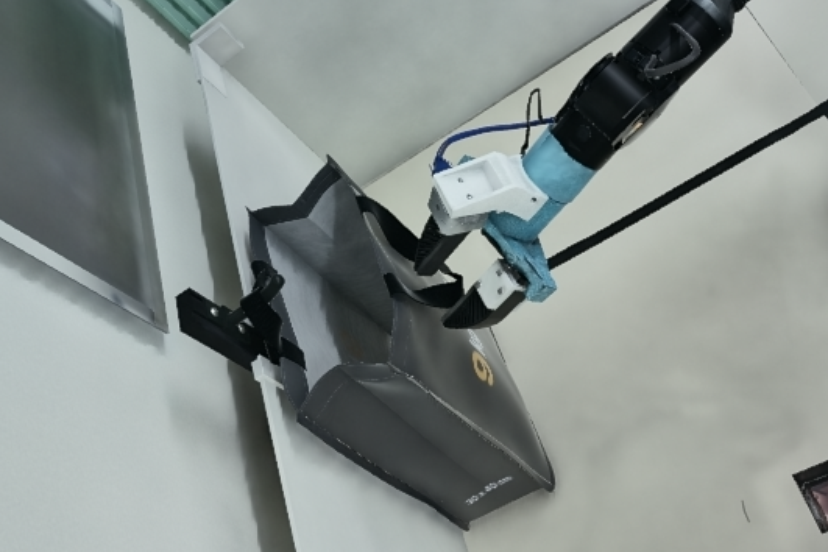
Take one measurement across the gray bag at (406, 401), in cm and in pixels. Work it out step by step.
True span ≈ 47.0 cm
Opposite edges: (304, 189), (469, 529)
Span in the image = √((469 - 304)² + (529 - 189)²) = 378 px
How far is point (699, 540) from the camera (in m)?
1.049
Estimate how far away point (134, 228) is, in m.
1.084
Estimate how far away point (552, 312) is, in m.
1.258
